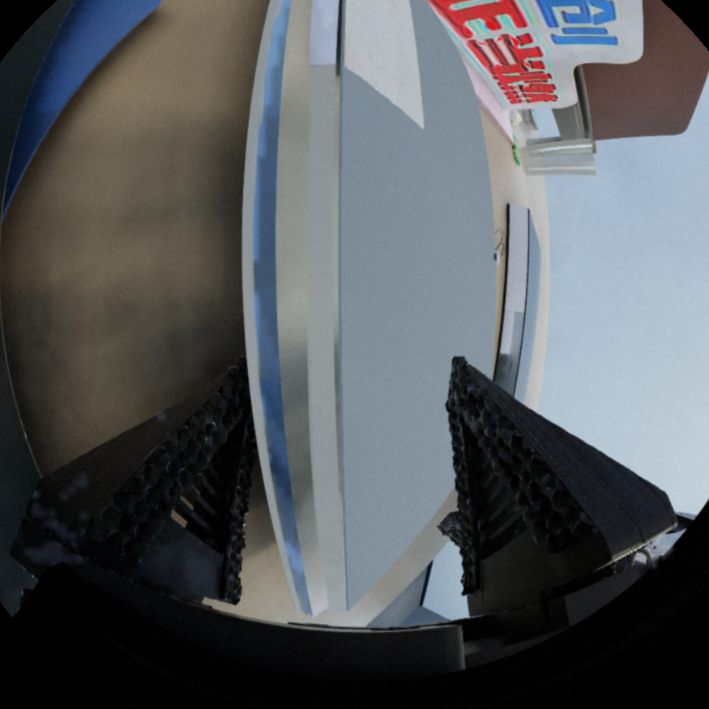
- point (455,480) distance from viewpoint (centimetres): 9
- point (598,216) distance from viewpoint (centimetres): 119
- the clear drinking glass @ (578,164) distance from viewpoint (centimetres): 32
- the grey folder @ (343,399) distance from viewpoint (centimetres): 8
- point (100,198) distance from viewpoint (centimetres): 6
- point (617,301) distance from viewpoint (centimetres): 122
